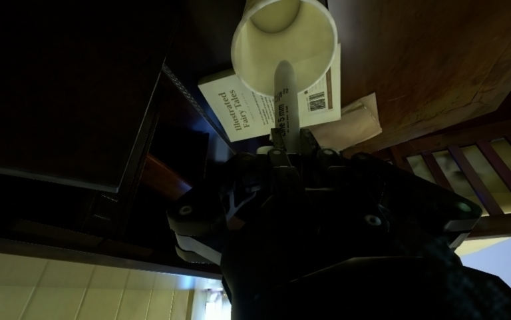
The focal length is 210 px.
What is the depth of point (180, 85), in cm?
32.7
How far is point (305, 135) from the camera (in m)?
0.153
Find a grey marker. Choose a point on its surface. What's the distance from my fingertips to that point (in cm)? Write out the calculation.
Where the fingertips would meet: at (288, 140), depth ≈ 17.2 cm
Grey marker: at (290, 111), depth ≈ 16.7 cm
Ahead = object depth − fingertip depth = 16.7 − 17.2 = -0.5 cm
Right of the fingertips ≈ 0.1 cm
Down from the fingertips ≈ -2.3 cm
Straight-line distance = √(ahead² + right² + down²) = √((-0.5)² + 0.1² + (-2.3)²) = 2.4 cm
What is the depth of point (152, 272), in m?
0.225
